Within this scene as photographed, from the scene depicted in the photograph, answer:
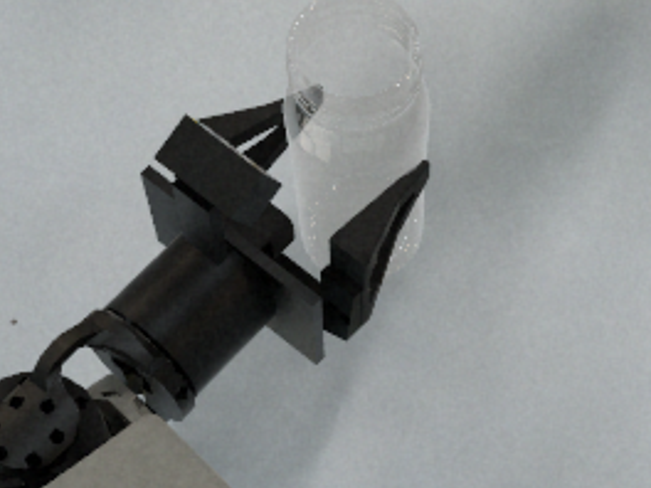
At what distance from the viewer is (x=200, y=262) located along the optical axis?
0.659 meters

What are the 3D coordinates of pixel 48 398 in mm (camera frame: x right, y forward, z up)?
(-114, 620, -64)

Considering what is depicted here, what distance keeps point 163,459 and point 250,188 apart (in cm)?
11.1

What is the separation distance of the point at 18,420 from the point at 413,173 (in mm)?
211

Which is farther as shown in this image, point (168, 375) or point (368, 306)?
point (368, 306)

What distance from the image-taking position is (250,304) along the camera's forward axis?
2.175 feet

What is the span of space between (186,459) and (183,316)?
3.55 inches

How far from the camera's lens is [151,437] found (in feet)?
1.945

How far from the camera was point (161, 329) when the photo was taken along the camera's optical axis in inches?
25.41

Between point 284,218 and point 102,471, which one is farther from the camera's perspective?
point 284,218

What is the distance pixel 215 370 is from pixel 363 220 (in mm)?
94

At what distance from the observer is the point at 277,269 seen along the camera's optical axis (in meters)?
0.652

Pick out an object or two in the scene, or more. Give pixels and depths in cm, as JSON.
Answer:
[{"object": "clear cylindrical container", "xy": [380, 131], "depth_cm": 65.5}]

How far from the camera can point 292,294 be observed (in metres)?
0.650

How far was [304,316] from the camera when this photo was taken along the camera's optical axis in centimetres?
66.1

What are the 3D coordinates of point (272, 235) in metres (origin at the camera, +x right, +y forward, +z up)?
(-0.023, 0.661, 0.004)

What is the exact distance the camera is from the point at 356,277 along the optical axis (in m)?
0.665
